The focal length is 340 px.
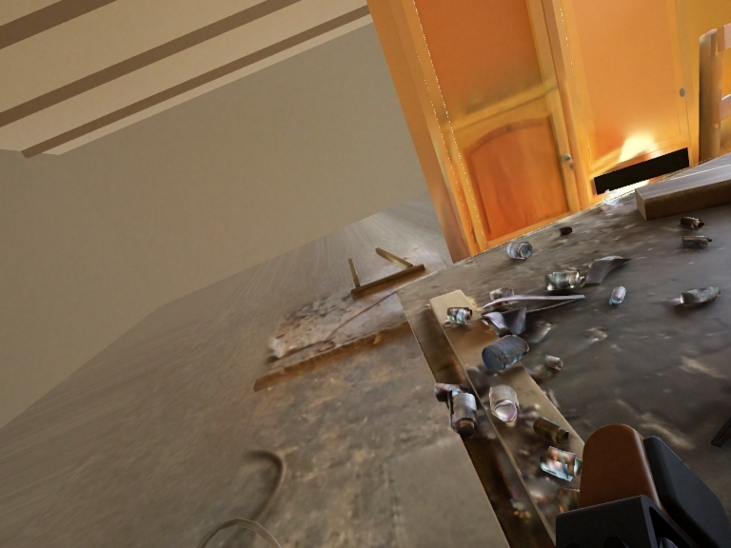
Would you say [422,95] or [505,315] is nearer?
[505,315]

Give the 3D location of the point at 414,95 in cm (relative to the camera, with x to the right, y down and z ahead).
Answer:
(20.3, -73.8, 139.0)

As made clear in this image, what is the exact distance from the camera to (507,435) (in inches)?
8.95

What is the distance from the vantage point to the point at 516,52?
132.5cm

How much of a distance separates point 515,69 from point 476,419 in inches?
59.84

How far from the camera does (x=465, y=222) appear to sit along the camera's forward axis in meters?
1.50

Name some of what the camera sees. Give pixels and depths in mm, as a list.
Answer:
- curled shaving (463, 407): 256 mm

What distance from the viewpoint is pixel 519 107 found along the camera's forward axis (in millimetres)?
1385

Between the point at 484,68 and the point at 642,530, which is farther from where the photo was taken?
the point at 484,68

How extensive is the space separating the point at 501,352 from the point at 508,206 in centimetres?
139.1

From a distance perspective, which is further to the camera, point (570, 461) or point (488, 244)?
point (488, 244)

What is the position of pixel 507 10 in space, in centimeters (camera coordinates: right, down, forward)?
(54.2, -100.3, 128.1)

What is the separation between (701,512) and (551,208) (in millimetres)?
1672

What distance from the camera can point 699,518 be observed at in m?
0.07

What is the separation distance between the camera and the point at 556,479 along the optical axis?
0.19 meters

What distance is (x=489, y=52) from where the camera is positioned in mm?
1322

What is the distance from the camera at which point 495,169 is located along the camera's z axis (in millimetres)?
1458

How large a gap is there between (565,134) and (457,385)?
1510 millimetres
